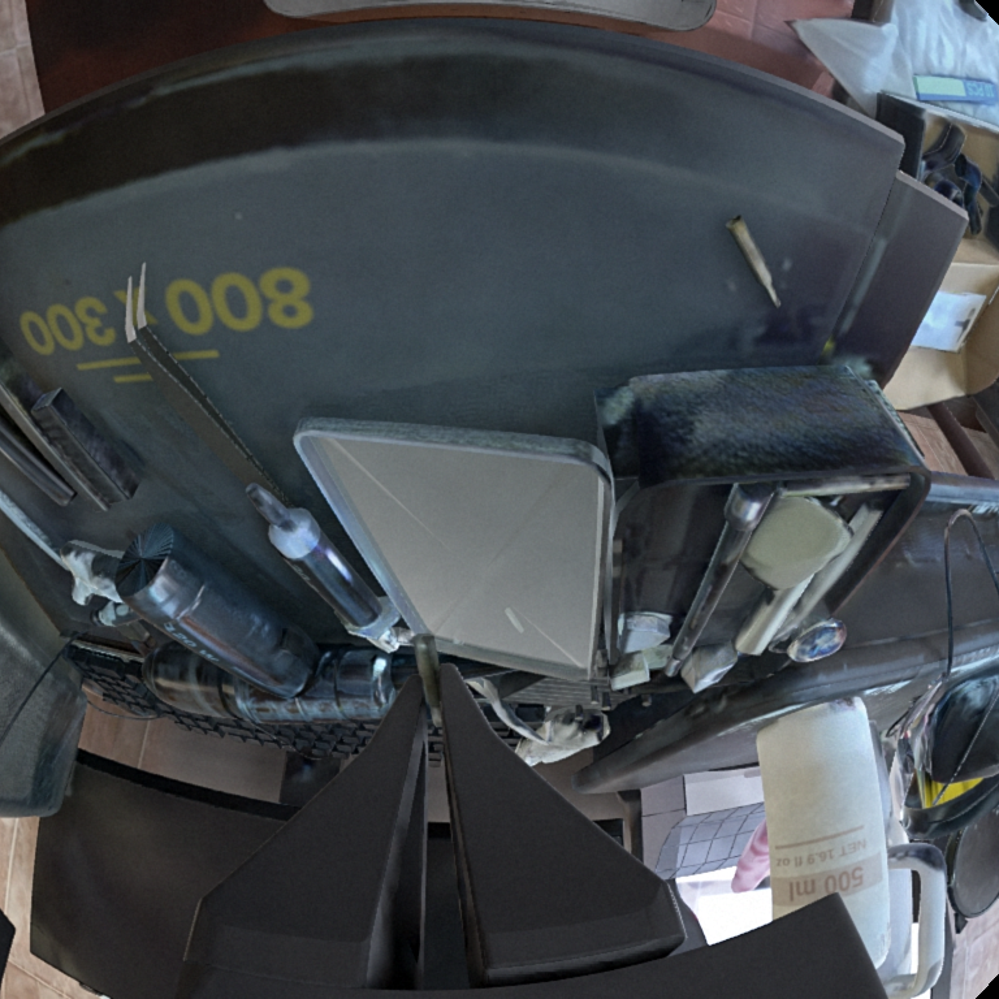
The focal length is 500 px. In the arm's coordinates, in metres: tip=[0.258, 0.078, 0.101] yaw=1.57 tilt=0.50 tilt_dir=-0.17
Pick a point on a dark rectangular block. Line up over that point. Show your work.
Dark rectangular block: pixel (56, 414)
Spot straight below the gripper: (447, 488)
Offset right in the image ≈ -0.135 m
Offset up in the image ≈ 0.028 m
Image right, in the arm's axes = (cos(yaw), sin(yaw)) = (cos(1.57), sin(1.57)) = (0.001, 1.000)
Image up, in the arm's axes = (-sin(yaw), cos(yaw)) = (-1.000, 0.001)
Move = offset right × image right + offset up × image up = -0.135 × (0.001, 1.000) + 0.028 × (-1.000, 0.001) = (-0.028, -0.135) m
New position = tip + move = (0.258, 0.078) + (-0.028, -0.135) = (0.230, -0.057) m
Distance to move = √((-0.028)² + (-0.135)²) = 0.138 m
Already lined up (within 0.02 m)? 0.138 ≥ 0.02, so no
